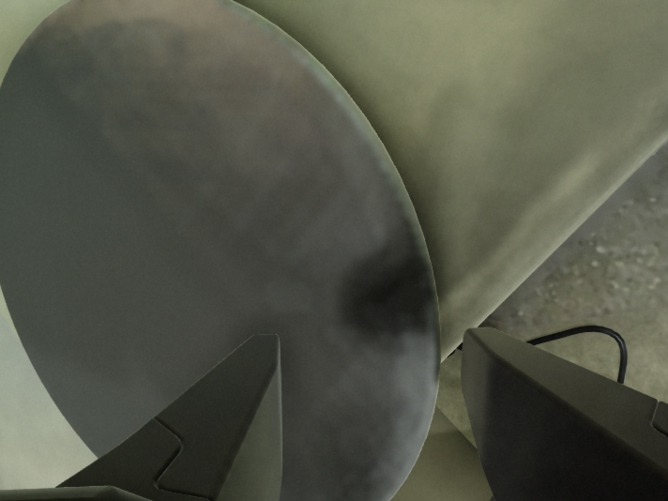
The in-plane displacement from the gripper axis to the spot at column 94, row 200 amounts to 0.051 m left and 0.016 m up.
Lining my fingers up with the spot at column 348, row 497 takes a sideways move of 0.002 m left.
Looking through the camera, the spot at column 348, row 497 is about 0.127 m away.
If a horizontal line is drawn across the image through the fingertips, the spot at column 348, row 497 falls below it.
